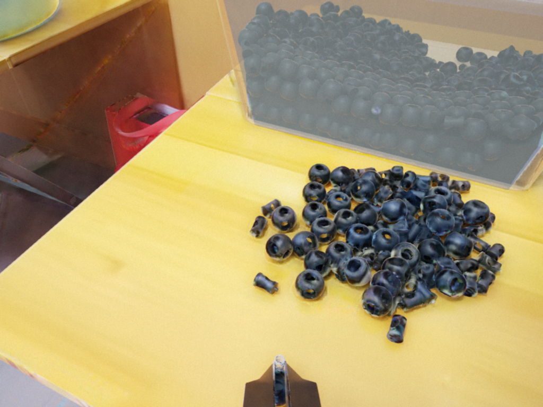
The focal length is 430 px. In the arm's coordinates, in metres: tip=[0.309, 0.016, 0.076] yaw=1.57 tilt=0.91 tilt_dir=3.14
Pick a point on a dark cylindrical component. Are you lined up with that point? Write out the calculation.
Dark cylindrical component: at (482, 284)
Spot straight below the gripper: (278, 384)
Error right in the picture ≈ 0.125 m
Error up in the picture ≈ 0.058 m
Picture right, in the arm's axes = (cos(yaw), sin(yaw)) = (cos(1.57), sin(1.57)) = (0.001, 1.000)
Picture up, in the arm's axes = (-sin(yaw), cos(yaw)) = (-1.000, 0.001)
Move = error right × picture right + error up × picture up = 0.125 × (0.001, 1.000) + 0.058 × (-1.000, 0.001) = (-0.058, 0.125) m
Target = tip + move = (0.309, 0.016) + (-0.058, 0.125) = (0.251, 0.141) m
Length of the move = √((-0.058)² + 0.125²) = 0.138 m
Lined up (within 0.02 m)? 0.138 ≥ 0.02, so no
